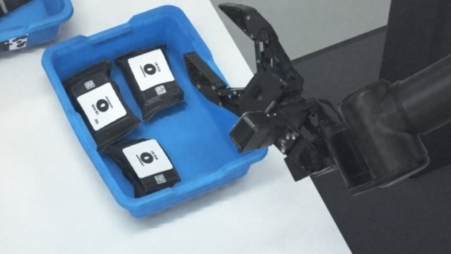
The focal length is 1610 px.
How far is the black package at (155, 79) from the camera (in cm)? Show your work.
Real size ~ 7.1 cm
Opposite edges: (129, 90), (172, 73)
Size in the image = sqrt((172 - 129)**2 + (90 - 73)**2) = 46 px
Depth = focal length * real size / size in the image = 1610 * 7.1 / 46 = 248.5 cm
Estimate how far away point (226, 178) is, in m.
2.345
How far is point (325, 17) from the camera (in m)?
3.588
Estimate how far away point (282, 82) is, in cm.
209.6
